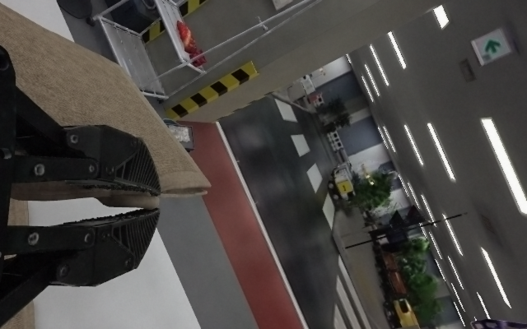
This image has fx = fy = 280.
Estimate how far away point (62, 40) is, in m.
0.263
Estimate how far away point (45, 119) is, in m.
0.100
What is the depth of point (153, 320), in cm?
48.2
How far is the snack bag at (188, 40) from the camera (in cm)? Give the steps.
Actual size ≈ 20.8 cm
Endpoints: (182, 23), (192, 52)
Apparent size = √((192 − 182)² + (52 − 23)²) = 31 px
Distance = focal length × actual size ÷ apparent size = 280 × 20.8 ÷ 31 = 187.9 cm
